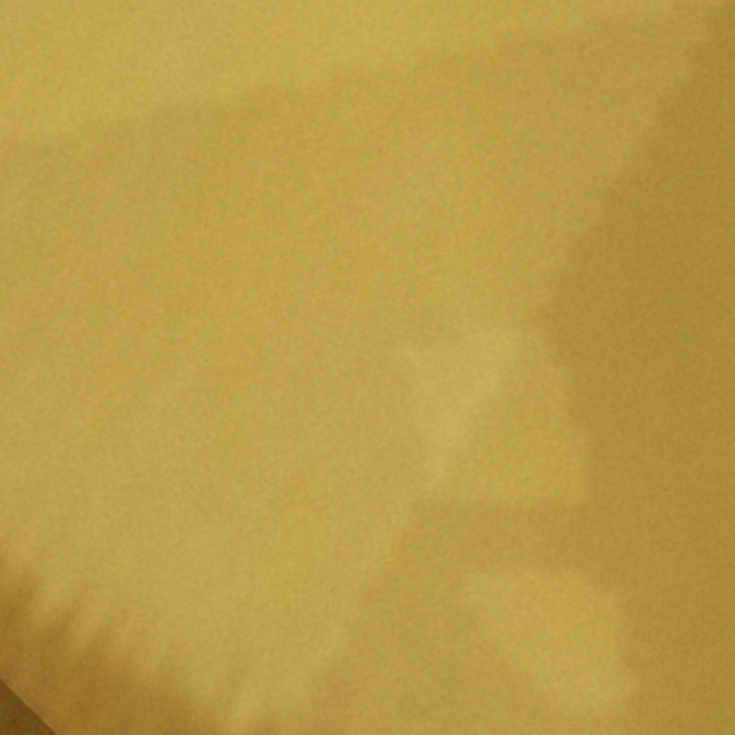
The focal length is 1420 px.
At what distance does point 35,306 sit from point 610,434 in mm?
57

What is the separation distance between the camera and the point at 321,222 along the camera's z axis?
0.437ft

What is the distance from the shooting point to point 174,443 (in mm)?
136

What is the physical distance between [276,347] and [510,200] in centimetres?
2.6

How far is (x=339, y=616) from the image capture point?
0.133 meters

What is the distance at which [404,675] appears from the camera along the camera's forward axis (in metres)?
0.131

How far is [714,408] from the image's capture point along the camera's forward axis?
126 millimetres

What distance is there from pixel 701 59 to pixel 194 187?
0.158 ft

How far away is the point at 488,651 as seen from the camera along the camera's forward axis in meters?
0.130

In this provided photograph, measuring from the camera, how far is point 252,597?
134mm

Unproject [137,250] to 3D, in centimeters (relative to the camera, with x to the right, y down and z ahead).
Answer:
(-2.2, -1.1, 13.7)

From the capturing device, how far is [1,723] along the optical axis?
207 mm

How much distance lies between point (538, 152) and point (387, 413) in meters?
0.027

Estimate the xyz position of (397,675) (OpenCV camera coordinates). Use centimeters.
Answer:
(0.3, 2.9, 13.1)

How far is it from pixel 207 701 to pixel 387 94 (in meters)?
0.060

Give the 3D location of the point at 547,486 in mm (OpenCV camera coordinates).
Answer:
(16, 11, 129)

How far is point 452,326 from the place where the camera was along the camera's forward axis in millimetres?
131
